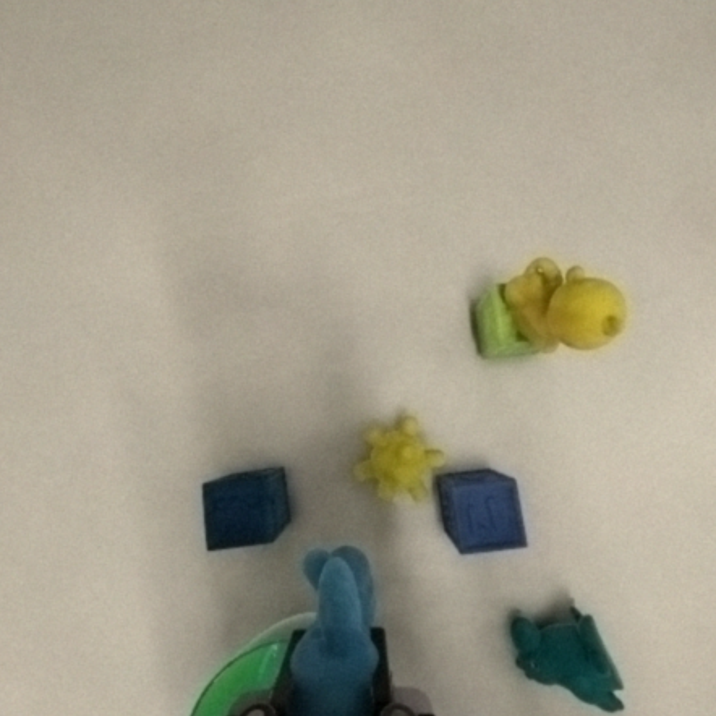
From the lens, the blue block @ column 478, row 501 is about 24 cm away.
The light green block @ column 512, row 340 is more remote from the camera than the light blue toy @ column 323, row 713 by 17 cm.
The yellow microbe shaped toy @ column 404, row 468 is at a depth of 24 cm.
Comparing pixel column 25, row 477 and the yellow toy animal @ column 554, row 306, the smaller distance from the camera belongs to the yellow toy animal @ column 554, row 306.
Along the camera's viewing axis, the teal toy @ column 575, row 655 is 22 cm out.
